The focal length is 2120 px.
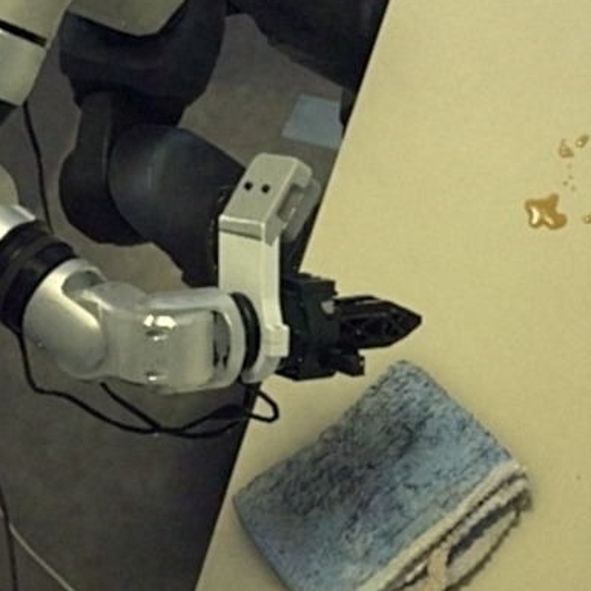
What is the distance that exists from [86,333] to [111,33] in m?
0.456

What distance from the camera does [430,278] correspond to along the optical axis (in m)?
1.509

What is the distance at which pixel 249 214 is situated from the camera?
1.275 metres

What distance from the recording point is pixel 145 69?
1.653 m

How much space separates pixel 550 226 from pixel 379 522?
262 millimetres

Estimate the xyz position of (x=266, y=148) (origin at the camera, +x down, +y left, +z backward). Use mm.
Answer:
(-170, 34, -2437)

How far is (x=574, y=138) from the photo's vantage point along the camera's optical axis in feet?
5.090

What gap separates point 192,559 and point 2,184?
38.09 inches

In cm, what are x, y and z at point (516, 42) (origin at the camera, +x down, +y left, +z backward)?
(-19.1, -16.7, -158.8)

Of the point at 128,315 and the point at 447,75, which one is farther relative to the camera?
the point at 447,75

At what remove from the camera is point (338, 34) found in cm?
182.9

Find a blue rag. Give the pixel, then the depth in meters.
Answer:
(409, 518), 1.410 meters

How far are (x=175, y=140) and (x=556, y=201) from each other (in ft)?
1.057

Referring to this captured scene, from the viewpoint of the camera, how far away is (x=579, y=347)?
1482 millimetres

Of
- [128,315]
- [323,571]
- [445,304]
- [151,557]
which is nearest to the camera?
[128,315]

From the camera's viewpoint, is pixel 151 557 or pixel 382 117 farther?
pixel 151 557

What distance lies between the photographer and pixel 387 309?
1.333 m

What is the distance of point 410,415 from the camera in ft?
4.706
